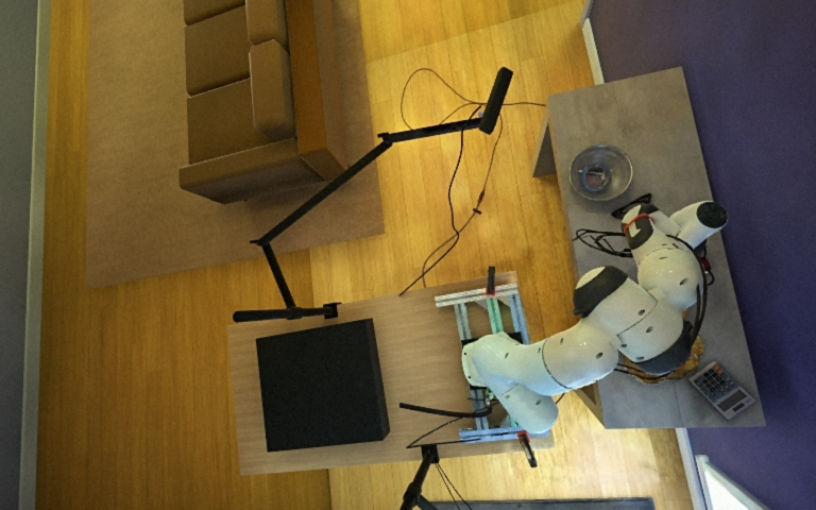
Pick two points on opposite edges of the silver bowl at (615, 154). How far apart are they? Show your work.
Actual size ≈ 19.0 cm
Opposite edges: (600, 144), (600, 200)
Size in pixels = 200 - 144 = 56 px
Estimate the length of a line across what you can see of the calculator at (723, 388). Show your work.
Actual size ≈ 10.4 cm
Opposite edges: (709, 403), (734, 378)
Size in pixels = √((734 - 709)² + (403 - 378)²) = 35 px
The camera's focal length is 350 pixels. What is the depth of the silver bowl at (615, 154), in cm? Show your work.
Distance from the camera = focal length × actual size / size in pixels = 350 × 19.0 / 56 = 118.8 cm
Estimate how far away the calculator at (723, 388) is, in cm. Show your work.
Distance from the camera = focal length × actual size / size in pixels = 350 × 10.4 / 35 = 104.0 cm
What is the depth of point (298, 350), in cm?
133.4
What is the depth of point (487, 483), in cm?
192.0
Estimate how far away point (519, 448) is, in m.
1.198
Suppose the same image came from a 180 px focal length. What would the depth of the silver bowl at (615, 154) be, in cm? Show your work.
Distance from the camera = focal length × actual size / size in pixels = 180 × 19.0 / 56 = 61.1 cm
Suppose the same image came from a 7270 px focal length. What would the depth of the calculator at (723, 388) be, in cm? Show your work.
Distance from the camera = focal length × actual size / size in pixels = 7270 × 10.4 / 35 = 2160.2 cm
